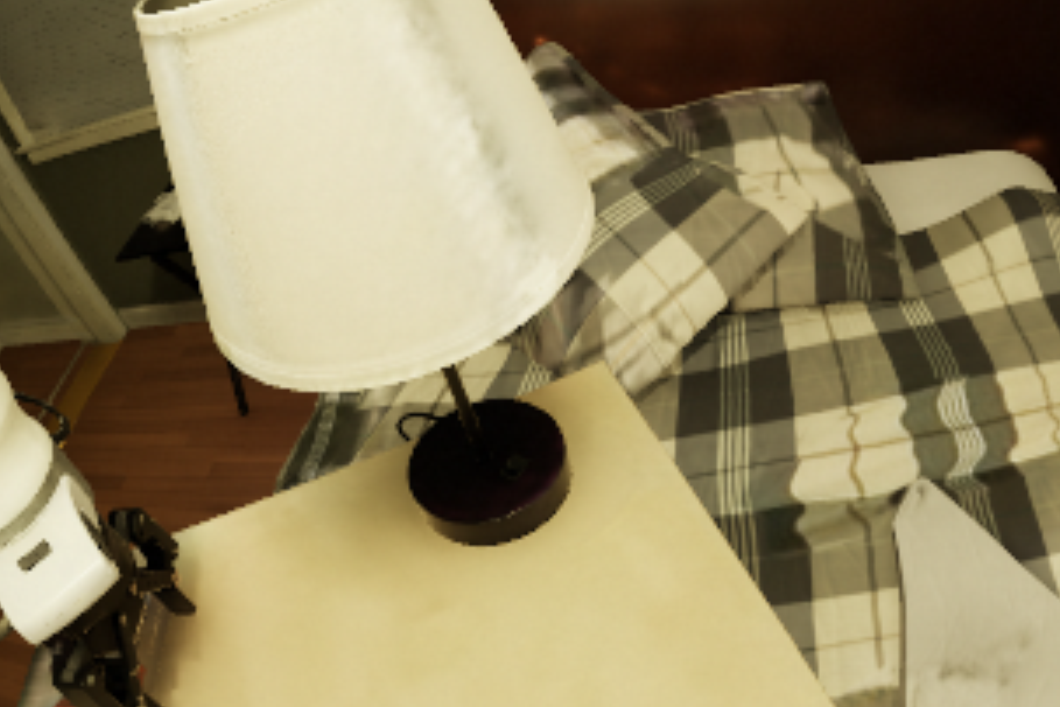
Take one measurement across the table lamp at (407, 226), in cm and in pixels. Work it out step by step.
Real size ≈ 19.6 cm
Edge pixels: (199, 282), (587, 178)
Apparent size = √((587 - 199)² + (282 - 178)²) = 402 px
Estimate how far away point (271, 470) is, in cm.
211.5
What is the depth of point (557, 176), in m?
0.364
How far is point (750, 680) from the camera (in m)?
0.414
